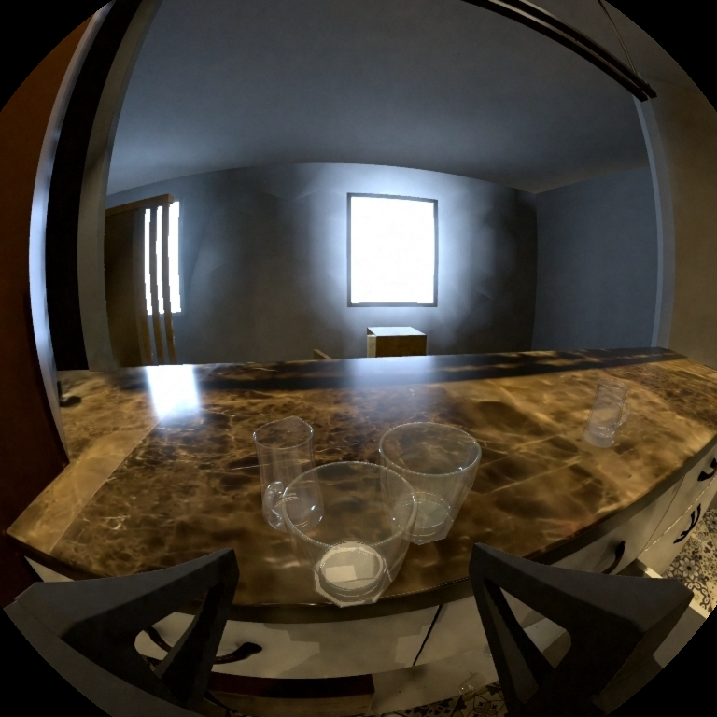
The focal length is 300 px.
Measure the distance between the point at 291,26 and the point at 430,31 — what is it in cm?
71.3

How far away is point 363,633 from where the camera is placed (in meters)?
0.179

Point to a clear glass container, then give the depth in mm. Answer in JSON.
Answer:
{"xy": [600, 411], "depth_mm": 308}

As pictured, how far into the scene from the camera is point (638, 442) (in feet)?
0.991

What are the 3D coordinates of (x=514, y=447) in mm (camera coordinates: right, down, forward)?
(204, 117, 344)

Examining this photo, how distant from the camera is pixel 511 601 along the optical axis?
204 mm

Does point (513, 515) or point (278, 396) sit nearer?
point (513, 515)

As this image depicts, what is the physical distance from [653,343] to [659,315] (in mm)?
164

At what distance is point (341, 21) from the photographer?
807 millimetres

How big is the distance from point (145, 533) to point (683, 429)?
785mm

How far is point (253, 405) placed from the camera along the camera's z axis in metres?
0.484

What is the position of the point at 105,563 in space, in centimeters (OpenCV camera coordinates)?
(-21.1, 17.1, 14.3)

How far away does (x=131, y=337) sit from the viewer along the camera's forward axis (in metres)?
0.824

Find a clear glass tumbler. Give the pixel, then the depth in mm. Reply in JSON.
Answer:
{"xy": [364, 556], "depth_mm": 125}

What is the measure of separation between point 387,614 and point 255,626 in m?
0.107

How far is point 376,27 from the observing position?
0.852 meters

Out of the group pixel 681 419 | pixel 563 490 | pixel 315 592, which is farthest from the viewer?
pixel 681 419

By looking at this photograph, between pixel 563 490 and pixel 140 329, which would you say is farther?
pixel 140 329

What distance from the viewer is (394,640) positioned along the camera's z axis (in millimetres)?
192
